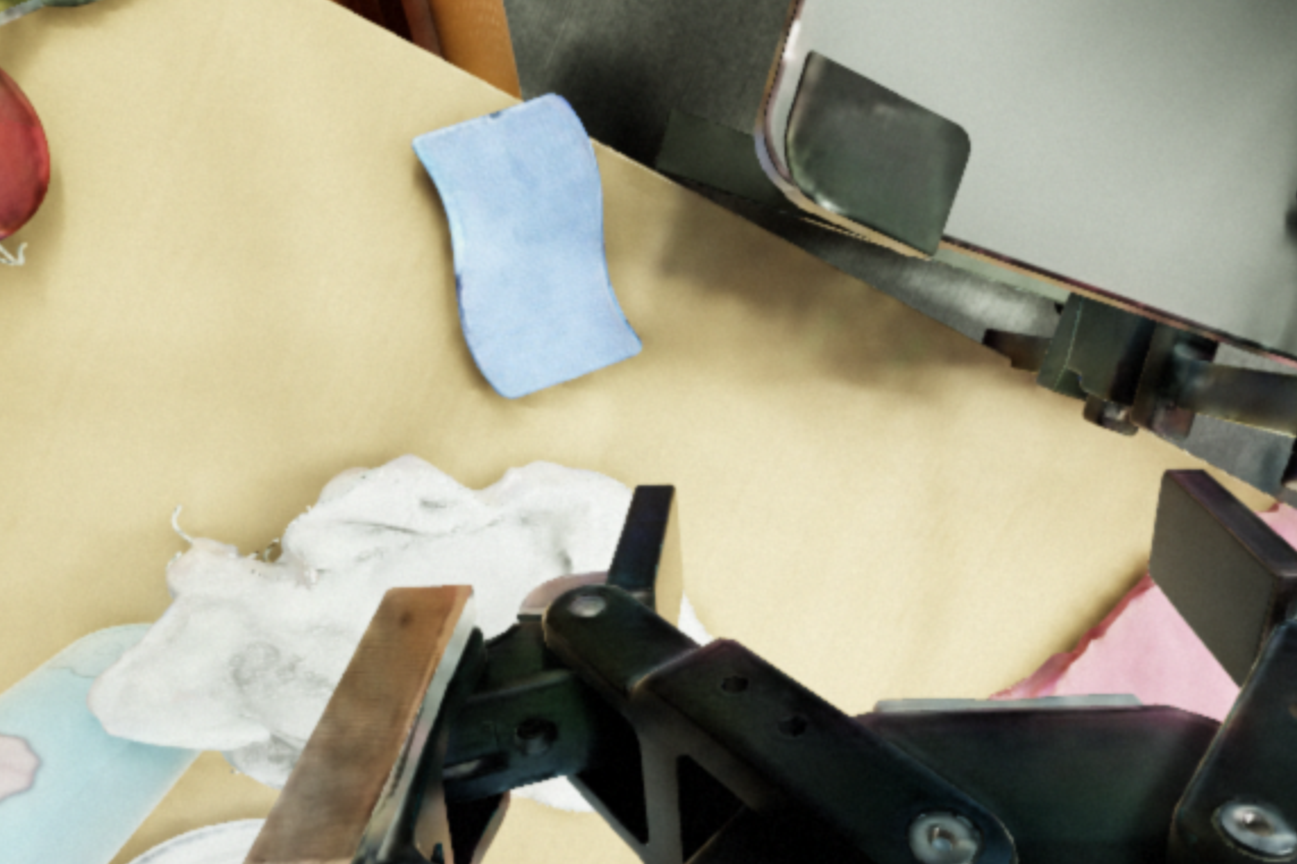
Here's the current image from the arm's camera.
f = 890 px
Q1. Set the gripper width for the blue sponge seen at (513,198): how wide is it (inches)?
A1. 2.4

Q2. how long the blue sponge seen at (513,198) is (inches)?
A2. 4.2

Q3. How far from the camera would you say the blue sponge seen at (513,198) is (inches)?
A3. 13.7

